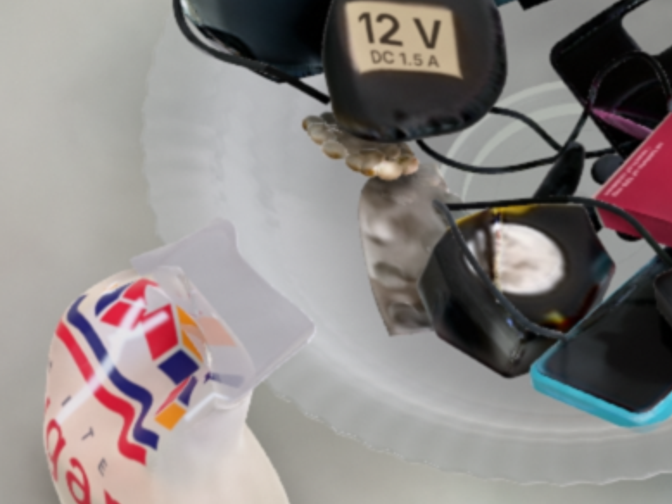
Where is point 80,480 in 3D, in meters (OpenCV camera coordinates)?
(-0.110, 0.099, 1.750)

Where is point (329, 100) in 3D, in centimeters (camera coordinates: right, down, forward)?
(-0.3, -7.0, 188.9)

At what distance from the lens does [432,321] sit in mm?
1821

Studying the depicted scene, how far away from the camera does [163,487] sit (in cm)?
171.7

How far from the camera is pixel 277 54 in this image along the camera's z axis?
1877 millimetres

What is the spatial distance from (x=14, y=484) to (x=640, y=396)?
297 millimetres

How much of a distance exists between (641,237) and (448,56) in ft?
0.419

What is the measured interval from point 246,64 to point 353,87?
5.0cm

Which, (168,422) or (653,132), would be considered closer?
(168,422)

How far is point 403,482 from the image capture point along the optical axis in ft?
5.999

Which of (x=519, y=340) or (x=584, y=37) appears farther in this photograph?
(x=584, y=37)

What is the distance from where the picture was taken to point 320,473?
6.021 feet

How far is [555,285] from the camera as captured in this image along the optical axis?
1.803 m

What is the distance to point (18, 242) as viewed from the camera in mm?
1919

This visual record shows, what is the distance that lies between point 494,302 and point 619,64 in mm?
173

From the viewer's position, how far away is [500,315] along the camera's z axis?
1789mm

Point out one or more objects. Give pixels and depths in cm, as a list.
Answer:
- black charger (393, 76): 186.8 cm
- white sugar bag (149, 361): 173.7 cm
- small brown trinket (370, 166): 185.8 cm
